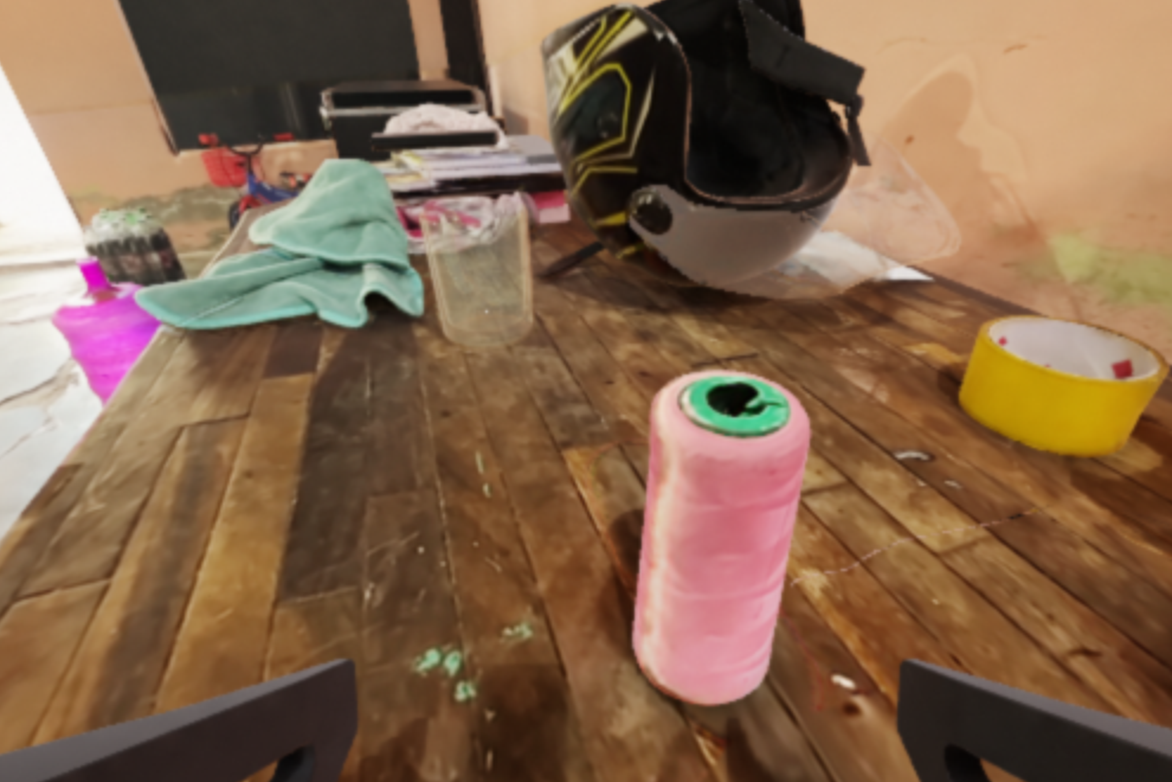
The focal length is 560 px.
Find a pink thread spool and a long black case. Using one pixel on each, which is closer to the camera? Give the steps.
Pink thread spool: at (716, 645), depth ≈ 17.9 cm
Long black case: at (420, 140), depth ≈ 70.8 cm
Comparison: 17.9 < 70.8
Closer to the camera: pink thread spool
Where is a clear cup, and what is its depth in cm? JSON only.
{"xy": [477, 261], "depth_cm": 40.7}
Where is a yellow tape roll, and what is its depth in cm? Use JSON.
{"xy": [1059, 401], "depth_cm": 31.0}
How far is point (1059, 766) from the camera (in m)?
0.068
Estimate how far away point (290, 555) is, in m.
0.265
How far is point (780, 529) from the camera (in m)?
0.162
